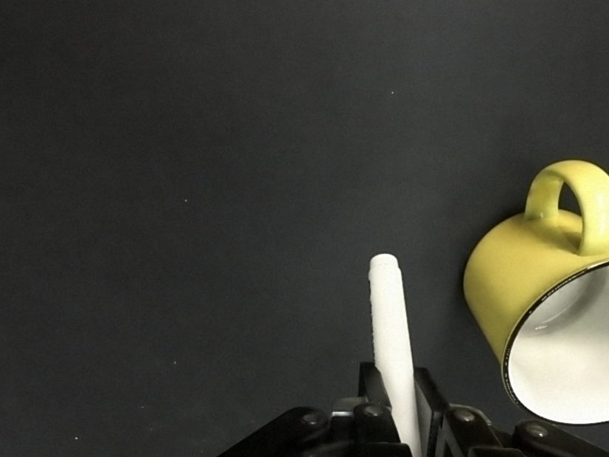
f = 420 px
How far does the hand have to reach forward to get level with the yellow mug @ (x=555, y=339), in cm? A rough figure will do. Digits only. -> 10
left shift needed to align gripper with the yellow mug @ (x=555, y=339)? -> No
